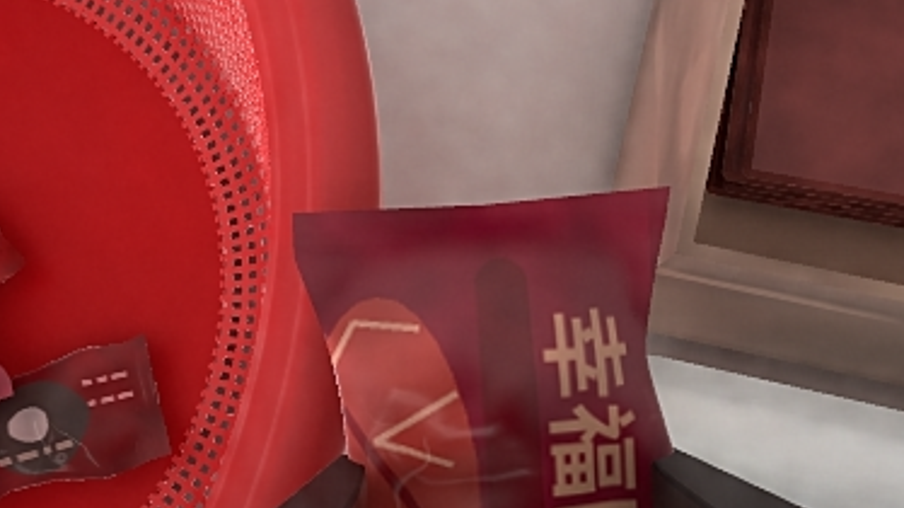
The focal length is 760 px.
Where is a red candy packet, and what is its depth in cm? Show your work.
Location: (95, 393)
Edge pixels: (23, 375), (56, 481)
Size in pixels = √((56 − 23)² + (481 − 375)²) = 111 px
Physical size ≈ 3.4 cm
Distance = focal length × physical size / size in pixels = 760 × 3.4 / 111 = 23.3 cm
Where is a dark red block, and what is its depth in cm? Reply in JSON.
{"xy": [890, 22], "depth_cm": 23.0}
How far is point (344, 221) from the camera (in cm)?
10.3
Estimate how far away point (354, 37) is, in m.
0.142
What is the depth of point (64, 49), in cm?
26.1
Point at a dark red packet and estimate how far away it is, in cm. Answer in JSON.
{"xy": [511, 441], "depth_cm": 9.6}
